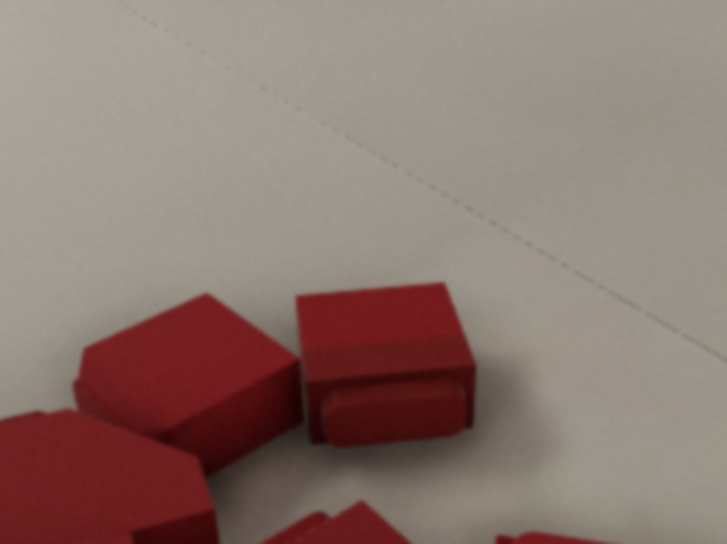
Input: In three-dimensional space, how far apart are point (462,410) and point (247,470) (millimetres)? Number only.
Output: 41
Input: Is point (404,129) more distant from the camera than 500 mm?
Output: no
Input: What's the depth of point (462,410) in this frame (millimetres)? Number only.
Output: 181
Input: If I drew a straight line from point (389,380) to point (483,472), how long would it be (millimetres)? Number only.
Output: 24
